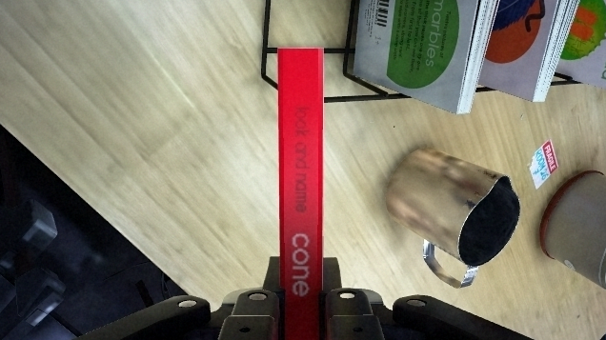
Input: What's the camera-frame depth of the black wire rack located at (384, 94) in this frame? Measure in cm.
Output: The black wire rack located at (384, 94) sits 34.7 cm from the camera.
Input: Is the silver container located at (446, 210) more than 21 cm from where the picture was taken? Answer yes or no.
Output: Yes.
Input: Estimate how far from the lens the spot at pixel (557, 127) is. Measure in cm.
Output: From where the picture was taken, the spot at pixel (557, 127) is about 55.9 cm away.
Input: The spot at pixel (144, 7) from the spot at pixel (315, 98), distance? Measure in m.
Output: Between the spot at pixel (144, 7) and the spot at pixel (315, 98), the distance is 0.192 m.
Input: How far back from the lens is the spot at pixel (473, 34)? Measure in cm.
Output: The z-distance from the camera to the spot at pixel (473, 34) is 29.7 cm.
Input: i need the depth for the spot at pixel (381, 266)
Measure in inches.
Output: The z-distance from the camera to the spot at pixel (381, 266) is 19.6 in.
